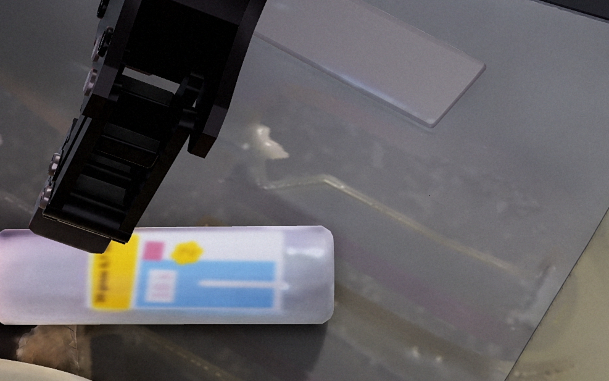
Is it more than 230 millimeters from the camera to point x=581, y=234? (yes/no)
Yes
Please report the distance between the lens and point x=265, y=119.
Roughly 520 millimeters
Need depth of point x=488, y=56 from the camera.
Roughly 552 millimeters
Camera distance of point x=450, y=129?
Roughly 527 millimeters
